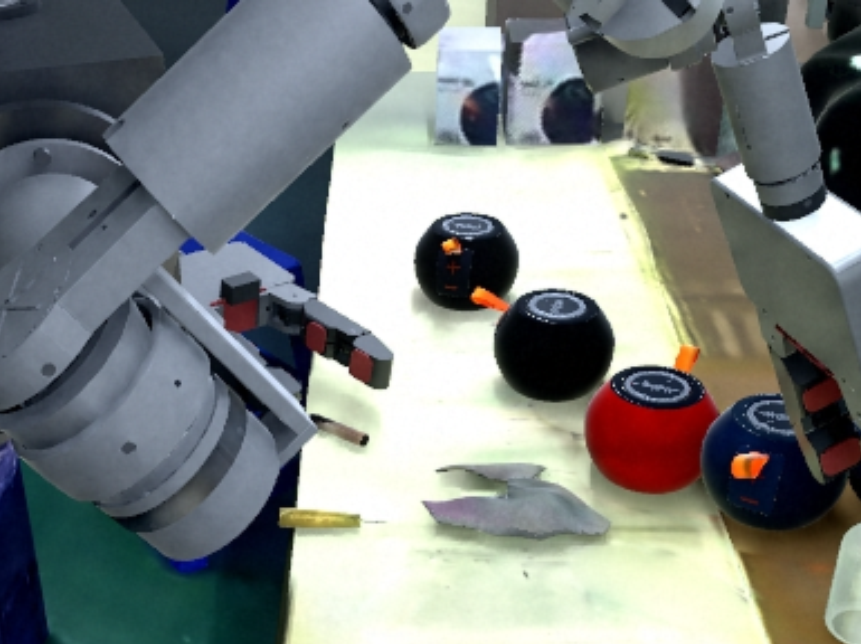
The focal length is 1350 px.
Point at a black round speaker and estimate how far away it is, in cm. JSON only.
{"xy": [571, 352], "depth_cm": 144.6}
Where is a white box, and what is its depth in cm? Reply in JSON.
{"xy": [475, 65], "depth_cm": 216.6}
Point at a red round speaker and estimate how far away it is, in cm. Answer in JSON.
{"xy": [629, 419], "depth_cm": 129.5}
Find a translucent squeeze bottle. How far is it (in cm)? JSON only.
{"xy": [859, 580], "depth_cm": 107.8}
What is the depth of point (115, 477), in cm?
62.1
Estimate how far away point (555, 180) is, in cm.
209.2
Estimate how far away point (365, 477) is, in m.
1.377
